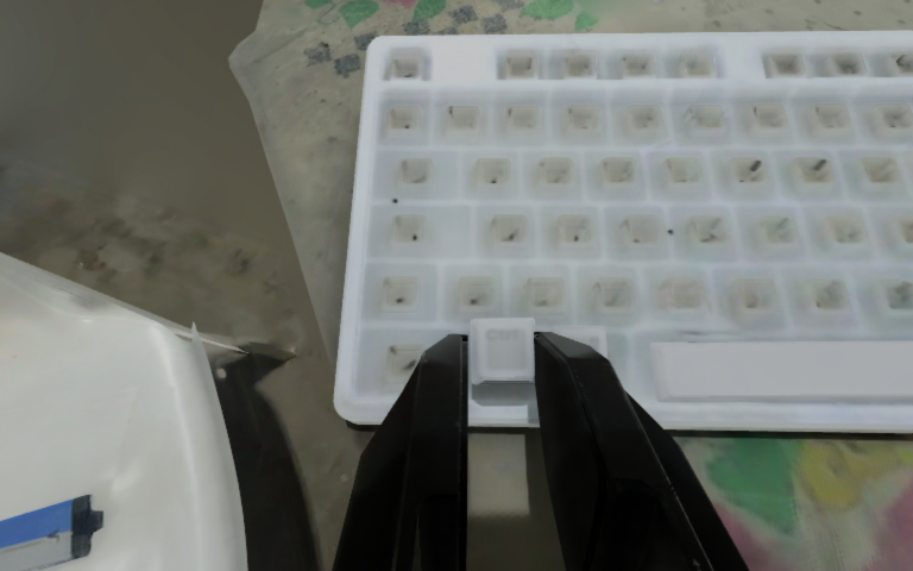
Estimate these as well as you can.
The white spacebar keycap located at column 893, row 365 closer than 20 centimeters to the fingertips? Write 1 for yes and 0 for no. 1
